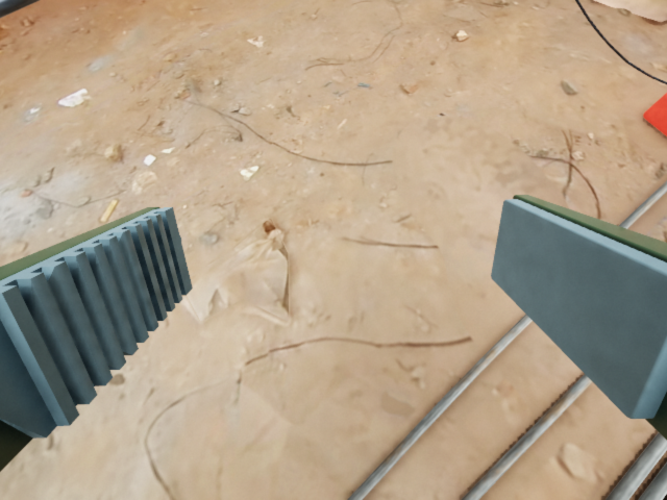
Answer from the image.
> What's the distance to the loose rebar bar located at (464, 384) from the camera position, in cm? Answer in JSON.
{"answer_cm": 27.3}
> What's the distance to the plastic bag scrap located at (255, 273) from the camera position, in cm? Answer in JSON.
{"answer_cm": 33.1}
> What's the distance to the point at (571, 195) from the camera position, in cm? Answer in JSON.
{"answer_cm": 34.9}
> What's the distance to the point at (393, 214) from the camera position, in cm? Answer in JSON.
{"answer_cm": 35.0}
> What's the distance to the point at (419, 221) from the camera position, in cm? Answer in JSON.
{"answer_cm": 34.8}
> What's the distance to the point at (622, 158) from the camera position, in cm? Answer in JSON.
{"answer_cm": 36.2}
